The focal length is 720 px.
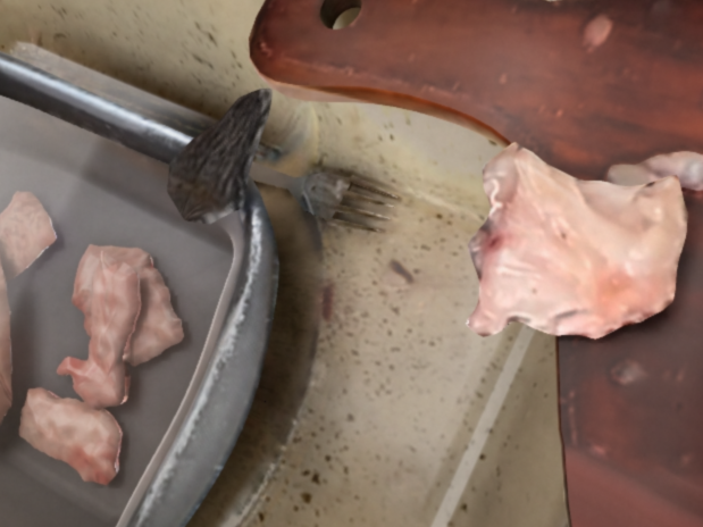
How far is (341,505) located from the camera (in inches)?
13.15

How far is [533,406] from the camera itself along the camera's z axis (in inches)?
11.65

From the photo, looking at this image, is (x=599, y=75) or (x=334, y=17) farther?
(x=334, y=17)

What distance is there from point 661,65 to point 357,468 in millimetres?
219

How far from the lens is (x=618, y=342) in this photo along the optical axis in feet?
0.63

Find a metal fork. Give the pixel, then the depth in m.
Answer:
(310,194), 0.367 m

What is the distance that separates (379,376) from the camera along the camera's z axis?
1.122 ft

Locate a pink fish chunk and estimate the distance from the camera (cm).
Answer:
(559, 259), 19.3 cm

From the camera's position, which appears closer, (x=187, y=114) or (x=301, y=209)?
(x=301, y=209)

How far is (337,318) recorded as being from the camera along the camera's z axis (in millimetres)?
355

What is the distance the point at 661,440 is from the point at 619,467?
0.042 feet

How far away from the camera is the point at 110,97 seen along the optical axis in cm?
42.8

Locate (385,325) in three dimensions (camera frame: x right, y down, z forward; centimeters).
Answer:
(1.6, 3.0, 34.7)

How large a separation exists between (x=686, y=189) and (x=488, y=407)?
0.505ft

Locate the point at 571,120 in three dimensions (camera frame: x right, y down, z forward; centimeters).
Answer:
(6.4, -4.2, 20.9)

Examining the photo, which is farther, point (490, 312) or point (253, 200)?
point (253, 200)

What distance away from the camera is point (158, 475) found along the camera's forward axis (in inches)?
11.73

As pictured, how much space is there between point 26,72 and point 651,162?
0.995 ft

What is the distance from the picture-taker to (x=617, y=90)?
0.680 feet
